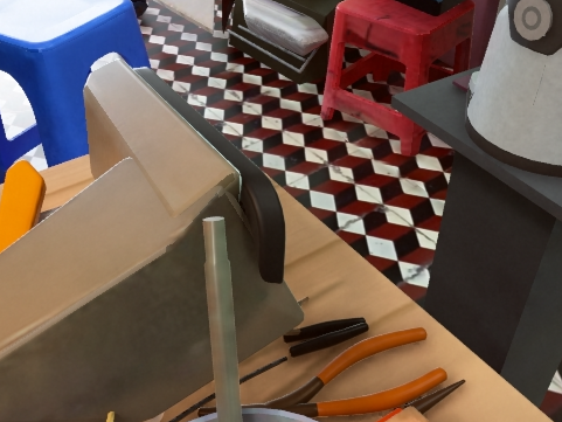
The estimated depth of the spot at <491, 68> from the camera is 52.3 centimeters.
The estimated depth of the pliers located at <300, 402> from the camera is 34.2 centimeters.
The estimated depth of the spot at <307, 410> from the camera is 33.7 centimeters.
The estimated depth of the spot at <22, 108> from the camera is 177.6 centimeters.
The estimated depth of the blue plastic stool located at <68, 22> from the camera is 116.7 centimeters.
The estimated depth of the spot at <306, 5> from the camera is 172.0 centimeters.
